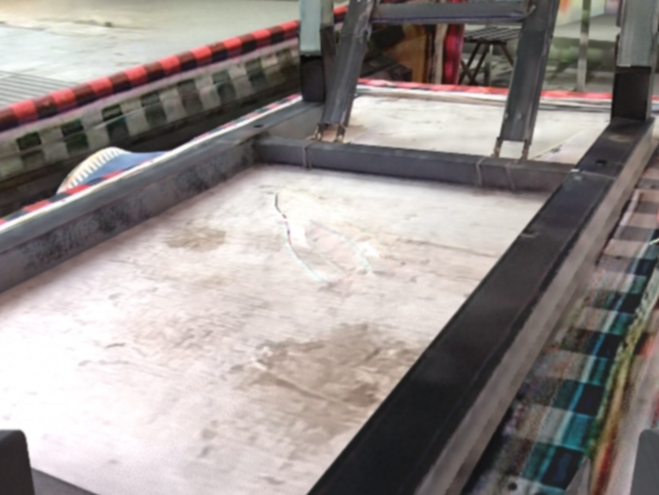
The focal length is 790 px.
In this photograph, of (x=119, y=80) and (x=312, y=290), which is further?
(x=119, y=80)

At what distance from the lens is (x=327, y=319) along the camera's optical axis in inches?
19.16

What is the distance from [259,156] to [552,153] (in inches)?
11.48

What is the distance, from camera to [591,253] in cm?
55.3

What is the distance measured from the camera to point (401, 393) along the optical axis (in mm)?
347

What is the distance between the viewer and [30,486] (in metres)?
0.092

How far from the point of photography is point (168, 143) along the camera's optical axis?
1.049m

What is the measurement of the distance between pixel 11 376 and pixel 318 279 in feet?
0.667

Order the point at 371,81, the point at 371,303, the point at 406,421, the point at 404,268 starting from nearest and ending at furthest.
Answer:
the point at 406,421, the point at 371,303, the point at 404,268, the point at 371,81

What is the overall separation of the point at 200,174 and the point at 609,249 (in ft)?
1.202

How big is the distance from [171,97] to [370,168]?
41.3cm

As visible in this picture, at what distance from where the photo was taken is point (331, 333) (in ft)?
1.542

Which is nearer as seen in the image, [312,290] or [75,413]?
[75,413]

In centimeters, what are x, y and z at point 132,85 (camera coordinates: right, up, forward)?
(-25.1, 20.7, 100.1)

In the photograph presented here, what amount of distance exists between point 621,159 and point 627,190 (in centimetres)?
3.7

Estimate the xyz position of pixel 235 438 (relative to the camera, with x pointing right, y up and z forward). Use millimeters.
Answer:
(-46, -92, 381)

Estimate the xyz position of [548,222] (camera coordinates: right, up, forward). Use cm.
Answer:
(14.5, 1.7, 52.0)

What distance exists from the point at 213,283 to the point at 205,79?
583 millimetres

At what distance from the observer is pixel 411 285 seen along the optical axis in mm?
522

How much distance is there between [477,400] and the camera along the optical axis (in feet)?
1.138

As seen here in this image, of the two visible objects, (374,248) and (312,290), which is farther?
(374,248)

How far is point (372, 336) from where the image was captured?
46.3 centimetres

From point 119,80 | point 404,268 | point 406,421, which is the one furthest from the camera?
point 119,80
